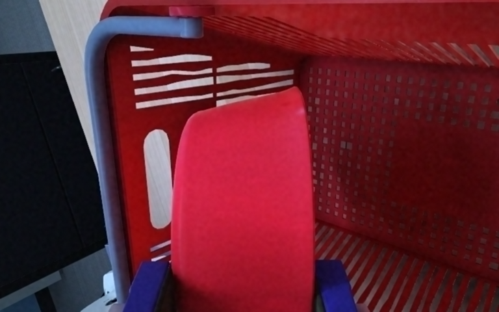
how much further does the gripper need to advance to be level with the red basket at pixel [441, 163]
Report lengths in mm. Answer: 105 mm
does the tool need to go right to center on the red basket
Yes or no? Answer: Yes
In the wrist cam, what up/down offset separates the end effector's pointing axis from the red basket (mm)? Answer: 5 mm up
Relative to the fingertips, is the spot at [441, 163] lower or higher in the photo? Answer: Higher
